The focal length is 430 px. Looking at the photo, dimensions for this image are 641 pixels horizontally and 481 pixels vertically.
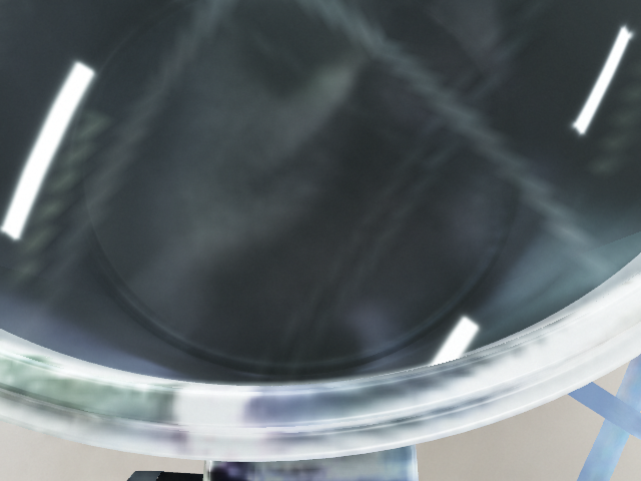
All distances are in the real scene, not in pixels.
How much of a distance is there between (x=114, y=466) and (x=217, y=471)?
12.8 centimetres

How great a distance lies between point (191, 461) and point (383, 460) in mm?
126

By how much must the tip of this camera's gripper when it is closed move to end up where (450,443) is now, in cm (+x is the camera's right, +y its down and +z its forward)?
(5.2, 2.7, 8.5)

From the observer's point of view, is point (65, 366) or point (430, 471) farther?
point (430, 471)

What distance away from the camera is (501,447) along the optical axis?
0.167 m

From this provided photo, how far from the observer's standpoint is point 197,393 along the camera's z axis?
1.61 inches

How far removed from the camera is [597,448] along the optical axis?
16.6cm

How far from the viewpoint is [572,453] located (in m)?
0.166

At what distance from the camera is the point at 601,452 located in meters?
0.166

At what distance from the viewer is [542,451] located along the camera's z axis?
0.546 ft

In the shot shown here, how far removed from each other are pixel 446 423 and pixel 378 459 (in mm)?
30

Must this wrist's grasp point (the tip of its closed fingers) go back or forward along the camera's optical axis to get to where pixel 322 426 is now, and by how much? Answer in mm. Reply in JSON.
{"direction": "back", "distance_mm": 41}

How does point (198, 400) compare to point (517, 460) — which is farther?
point (517, 460)

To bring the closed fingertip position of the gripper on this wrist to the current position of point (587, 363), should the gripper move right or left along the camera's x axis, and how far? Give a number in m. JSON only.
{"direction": "right", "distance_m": 0.030}

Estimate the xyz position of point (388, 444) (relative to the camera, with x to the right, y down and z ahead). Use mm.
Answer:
(7, 20, 42)

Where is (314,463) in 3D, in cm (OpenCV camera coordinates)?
(-0.1, 3.5, 6.7)

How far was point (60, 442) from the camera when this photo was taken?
0.552 ft

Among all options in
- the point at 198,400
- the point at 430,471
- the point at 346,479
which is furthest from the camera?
the point at 430,471

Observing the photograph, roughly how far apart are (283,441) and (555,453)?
0.168 meters

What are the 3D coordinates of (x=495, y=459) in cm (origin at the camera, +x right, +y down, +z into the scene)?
(6.7, 8.4, 16.6)

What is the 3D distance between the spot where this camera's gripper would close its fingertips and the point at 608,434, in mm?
144

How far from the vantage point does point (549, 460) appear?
16.6 cm

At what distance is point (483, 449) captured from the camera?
6.56 inches

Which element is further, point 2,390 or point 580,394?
point 580,394

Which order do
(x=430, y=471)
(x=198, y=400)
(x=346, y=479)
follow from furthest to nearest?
(x=430, y=471) > (x=346, y=479) > (x=198, y=400)

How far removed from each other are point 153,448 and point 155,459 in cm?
14.8

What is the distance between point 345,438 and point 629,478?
0.182 metres
